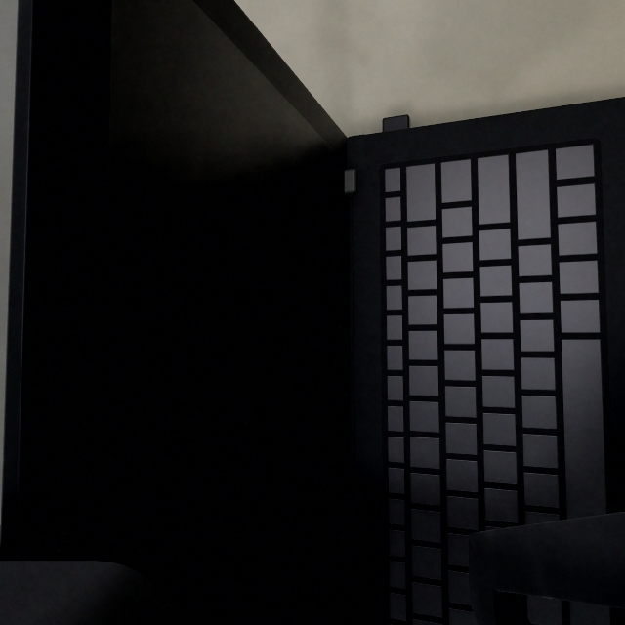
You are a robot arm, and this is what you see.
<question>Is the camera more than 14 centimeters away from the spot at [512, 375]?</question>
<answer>Yes.</answer>
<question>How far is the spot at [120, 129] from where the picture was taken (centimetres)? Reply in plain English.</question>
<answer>From the viewpoint of this photo, the spot at [120, 129] is 12.3 centimeters away.</answer>
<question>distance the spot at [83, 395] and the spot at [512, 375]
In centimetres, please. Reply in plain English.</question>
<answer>The spot at [83, 395] and the spot at [512, 375] sit about 20.5 centimeters from each other.</answer>
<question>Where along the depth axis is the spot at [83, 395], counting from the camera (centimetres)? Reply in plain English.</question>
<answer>From the look of it, the spot at [83, 395] is 11.1 centimeters from the camera.</answer>
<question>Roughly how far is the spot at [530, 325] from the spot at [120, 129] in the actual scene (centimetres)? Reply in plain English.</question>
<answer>A string stretched from the spot at [530, 325] to the spot at [120, 129] would measure 20.5 centimeters.</answer>
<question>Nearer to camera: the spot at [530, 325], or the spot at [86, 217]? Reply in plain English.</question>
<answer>Between the spot at [530, 325] and the spot at [86, 217], the one closer to the camera is the spot at [86, 217].</answer>
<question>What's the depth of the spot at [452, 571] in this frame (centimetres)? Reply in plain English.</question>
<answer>The spot at [452, 571] sits 26.0 centimeters from the camera.</answer>
